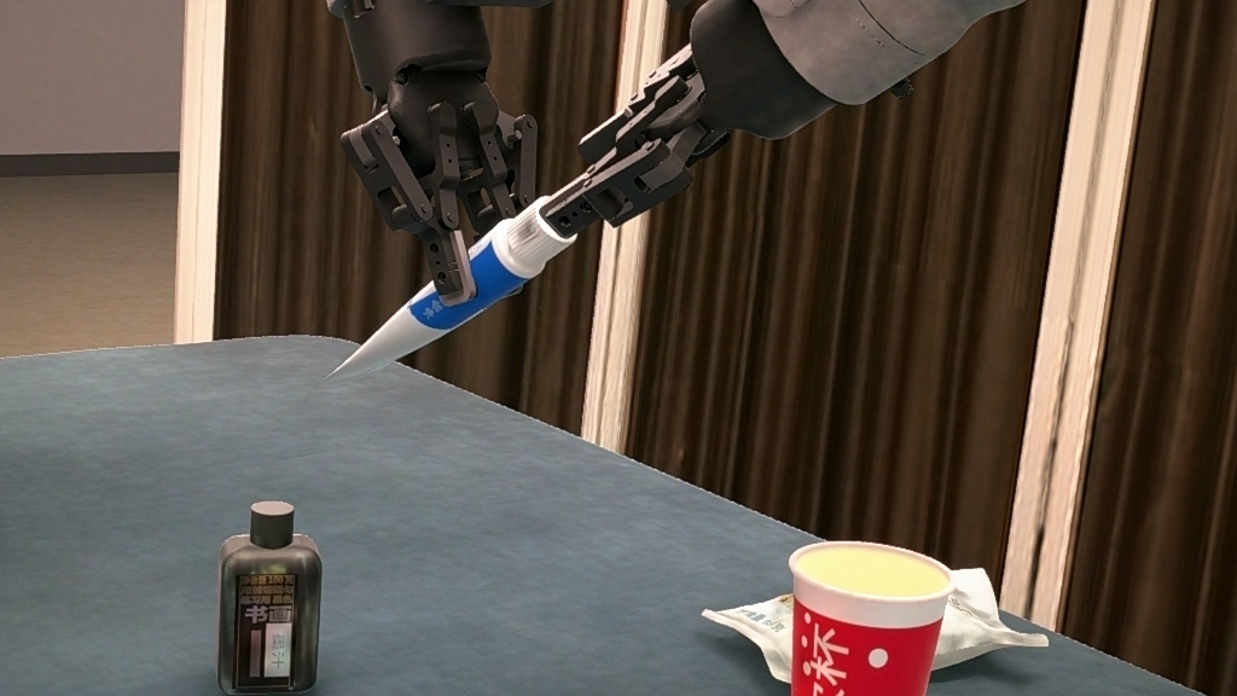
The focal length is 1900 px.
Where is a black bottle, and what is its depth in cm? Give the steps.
Position in the image: (272, 648)
Endpoints: (217, 596), (321, 600)
Span in pixels = √((321 − 217)² + (600 − 596)²) = 104 px
True span ≈ 5.0 cm
Distance from the camera = focal length × true span / span in pixels = 1900 × 5.0 / 104 = 91.3 cm
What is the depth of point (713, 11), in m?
0.885
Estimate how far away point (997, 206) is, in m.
1.635
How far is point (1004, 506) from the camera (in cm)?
166.5
